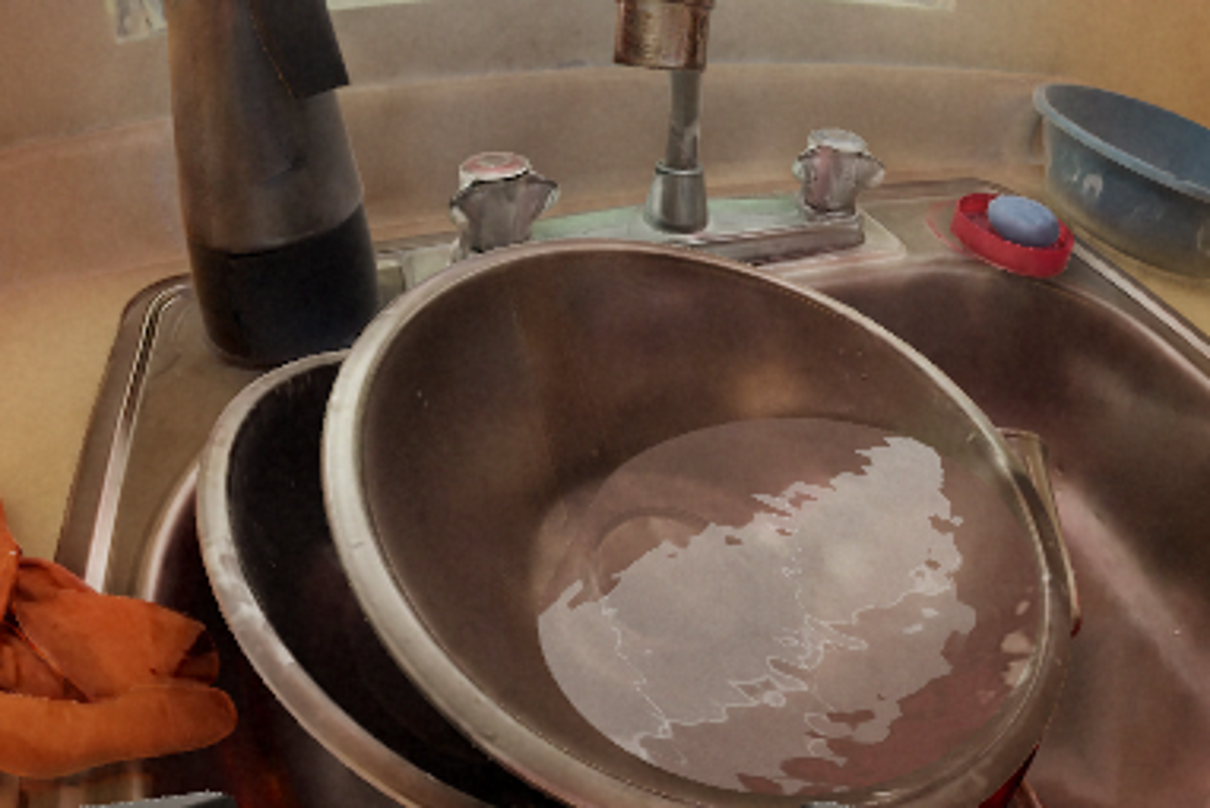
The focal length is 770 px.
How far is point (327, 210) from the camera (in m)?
0.329
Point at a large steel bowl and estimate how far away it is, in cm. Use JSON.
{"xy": [654, 457], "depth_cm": 34.7}
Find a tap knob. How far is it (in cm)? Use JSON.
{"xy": [486, 182], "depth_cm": 37.1}
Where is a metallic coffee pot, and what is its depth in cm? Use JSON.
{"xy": [254, 99], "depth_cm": 28.6}
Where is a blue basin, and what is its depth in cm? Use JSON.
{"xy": [1122, 201], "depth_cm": 42.4}
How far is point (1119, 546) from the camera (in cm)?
39.8
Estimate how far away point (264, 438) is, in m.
0.269
